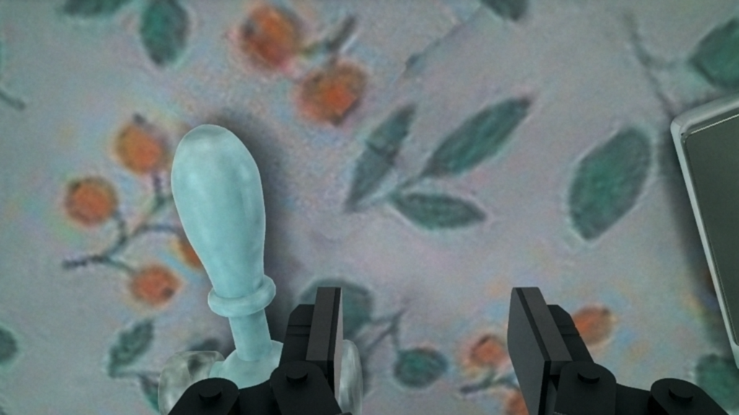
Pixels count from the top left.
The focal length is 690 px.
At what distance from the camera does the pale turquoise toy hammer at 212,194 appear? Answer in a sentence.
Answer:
The camera is separated from the pale turquoise toy hammer at 212,194 by 0.233 metres.
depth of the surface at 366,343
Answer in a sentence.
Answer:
In this image, the depth of the surface at 366,343 is roughly 0.295 metres.
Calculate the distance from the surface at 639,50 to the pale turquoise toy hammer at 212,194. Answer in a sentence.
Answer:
The 3D distance between the surface at 639,50 and the pale turquoise toy hammer at 212,194 comes to 0.157 metres.
